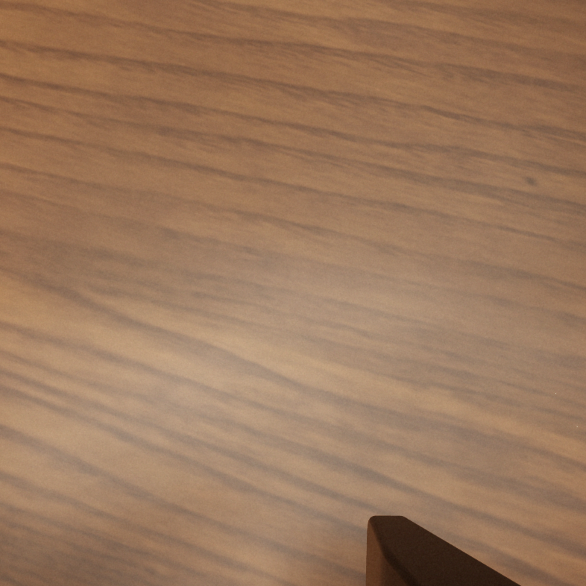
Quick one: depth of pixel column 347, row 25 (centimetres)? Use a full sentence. Seen from the camera, pixel column 347, row 25 lies at a depth of 23.3 centimetres.
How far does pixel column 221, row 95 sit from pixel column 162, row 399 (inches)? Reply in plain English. Straight-line distance, pixel column 162, row 399 to pixel column 221, row 95: 3.0 inches.
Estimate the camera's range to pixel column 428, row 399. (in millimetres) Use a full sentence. Seen from the camera, pixel column 428, row 399 lies at a depth of 211 millimetres.
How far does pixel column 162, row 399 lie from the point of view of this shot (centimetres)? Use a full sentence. Pixel column 162, row 399 appears at a camera distance of 21.1 centimetres.
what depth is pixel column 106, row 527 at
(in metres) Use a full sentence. From the viewpoint of this photo, pixel column 106, row 527 is 0.204 metres away.
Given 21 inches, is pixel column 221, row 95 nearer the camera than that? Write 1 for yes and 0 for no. 1
